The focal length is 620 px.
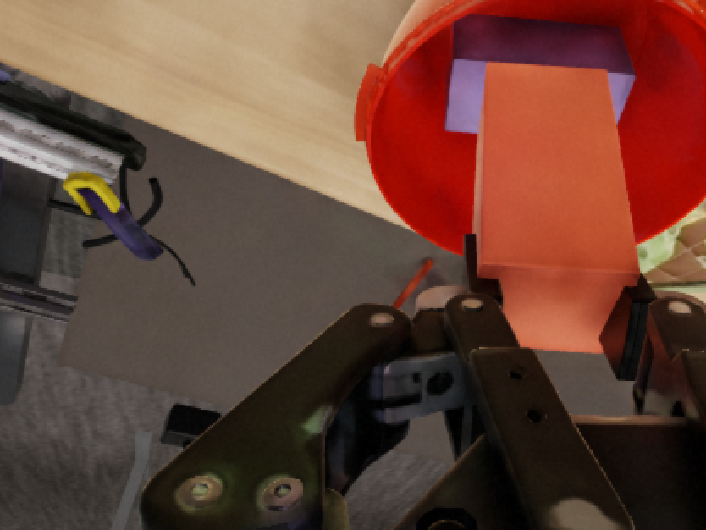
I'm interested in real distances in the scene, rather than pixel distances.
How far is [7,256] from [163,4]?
0.508m

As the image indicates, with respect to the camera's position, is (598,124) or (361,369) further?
(598,124)

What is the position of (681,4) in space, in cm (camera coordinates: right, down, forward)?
(9.7, -7.8, 16.7)

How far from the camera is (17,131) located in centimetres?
51.3

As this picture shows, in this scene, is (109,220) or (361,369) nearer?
(361,369)

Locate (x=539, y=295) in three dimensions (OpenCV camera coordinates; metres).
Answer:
(0.044, 0.007, 0.140)

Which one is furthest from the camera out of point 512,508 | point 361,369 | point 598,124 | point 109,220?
point 109,220

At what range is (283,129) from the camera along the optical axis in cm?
33.3

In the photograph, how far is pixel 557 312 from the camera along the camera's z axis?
5.70 inches

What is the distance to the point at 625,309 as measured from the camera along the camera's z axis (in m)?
0.131

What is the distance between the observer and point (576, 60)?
238 millimetres

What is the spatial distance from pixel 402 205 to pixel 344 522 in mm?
182

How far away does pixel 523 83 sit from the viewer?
17.1 centimetres

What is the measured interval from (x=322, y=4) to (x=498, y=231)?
177mm

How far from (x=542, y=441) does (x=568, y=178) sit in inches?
3.37

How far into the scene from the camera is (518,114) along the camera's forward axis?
163 millimetres

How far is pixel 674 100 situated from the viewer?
24.6 cm
